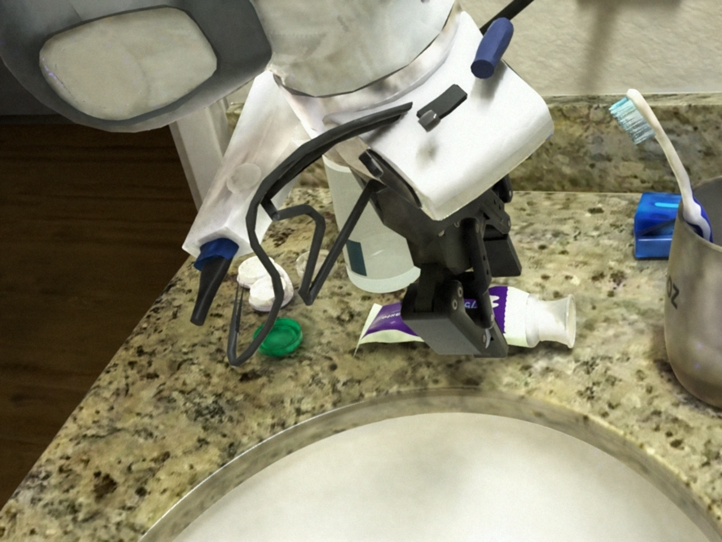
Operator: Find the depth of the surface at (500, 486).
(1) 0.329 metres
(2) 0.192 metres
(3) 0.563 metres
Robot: (3)
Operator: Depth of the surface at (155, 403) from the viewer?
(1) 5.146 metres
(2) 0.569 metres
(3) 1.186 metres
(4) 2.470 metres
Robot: (2)
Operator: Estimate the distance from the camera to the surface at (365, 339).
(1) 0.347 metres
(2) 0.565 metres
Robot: (2)
